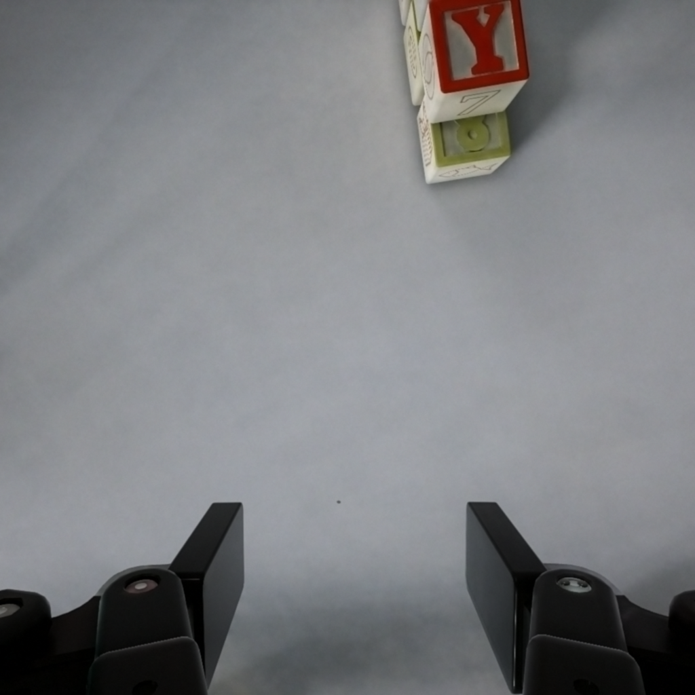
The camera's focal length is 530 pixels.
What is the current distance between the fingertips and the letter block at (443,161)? 14.5 cm.
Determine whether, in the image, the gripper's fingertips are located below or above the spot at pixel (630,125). Below.
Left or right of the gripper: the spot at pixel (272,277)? Left.
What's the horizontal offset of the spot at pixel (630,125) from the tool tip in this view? Right: 12.3 cm.
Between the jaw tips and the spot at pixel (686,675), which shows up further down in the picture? The spot at pixel (686,675).
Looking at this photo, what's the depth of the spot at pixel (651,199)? 23.6 cm.
